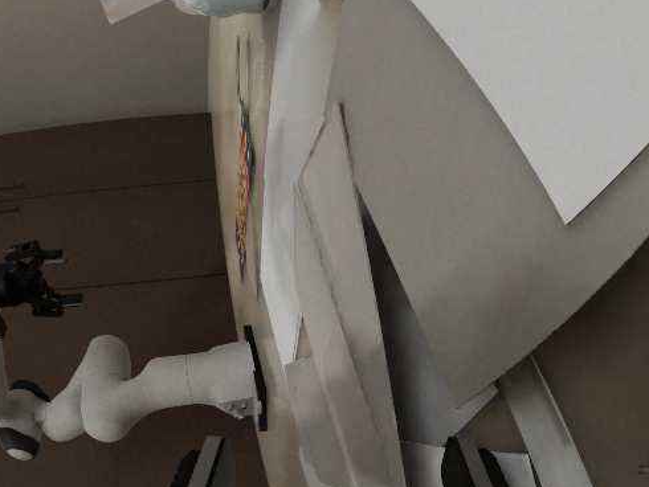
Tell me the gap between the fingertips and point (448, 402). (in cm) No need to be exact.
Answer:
5 centimetres
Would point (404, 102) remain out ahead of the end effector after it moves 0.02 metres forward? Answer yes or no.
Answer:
No
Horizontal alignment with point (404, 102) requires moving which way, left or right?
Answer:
Right
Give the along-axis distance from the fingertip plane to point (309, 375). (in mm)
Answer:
191 millimetres
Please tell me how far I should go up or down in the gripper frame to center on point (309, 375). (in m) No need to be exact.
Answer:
Down: 0.10 metres
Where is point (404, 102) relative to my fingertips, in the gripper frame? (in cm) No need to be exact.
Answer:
Right: 2 centimetres, up: 11 centimetres and forward: 1 centimetre
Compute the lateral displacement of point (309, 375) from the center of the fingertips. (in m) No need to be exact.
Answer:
Left: 0.02 metres
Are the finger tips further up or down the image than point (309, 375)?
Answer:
Down
